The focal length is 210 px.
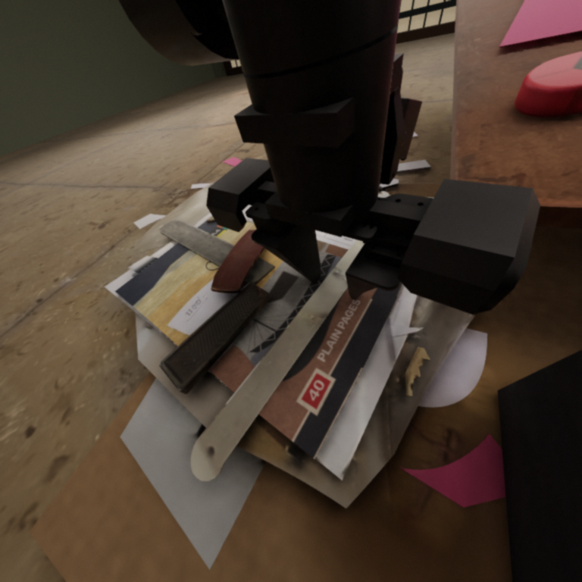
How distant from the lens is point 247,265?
0.226 metres

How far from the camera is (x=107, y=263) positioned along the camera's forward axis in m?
0.410

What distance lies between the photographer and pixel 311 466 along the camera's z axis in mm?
132

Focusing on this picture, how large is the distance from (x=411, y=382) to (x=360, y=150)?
15.5 centimetres

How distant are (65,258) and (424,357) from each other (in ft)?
2.145

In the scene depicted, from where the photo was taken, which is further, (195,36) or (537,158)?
(537,158)

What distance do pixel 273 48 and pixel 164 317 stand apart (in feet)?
0.723

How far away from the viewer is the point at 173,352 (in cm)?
17.9

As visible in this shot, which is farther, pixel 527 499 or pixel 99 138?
pixel 99 138

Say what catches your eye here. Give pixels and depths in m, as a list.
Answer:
- red-brown sanding block [237,264]: 0.229 m
- silver metal ruler [214,449]: 0.138 m
- notebook [311,399]: 0.148 m
- grey metal blade [197,240]: 0.293 m

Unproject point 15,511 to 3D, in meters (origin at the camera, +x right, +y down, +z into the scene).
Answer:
(-0.238, 0.190, 0.185)

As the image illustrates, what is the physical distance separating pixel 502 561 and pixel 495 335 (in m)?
0.146

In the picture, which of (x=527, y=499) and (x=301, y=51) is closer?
(x=301, y=51)

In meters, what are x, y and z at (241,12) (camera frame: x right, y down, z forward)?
(-0.014, -0.081, 0.062)

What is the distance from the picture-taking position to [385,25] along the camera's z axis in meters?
0.064

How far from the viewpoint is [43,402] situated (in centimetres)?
24.6

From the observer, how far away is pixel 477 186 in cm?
9.9

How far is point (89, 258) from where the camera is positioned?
0.434 metres
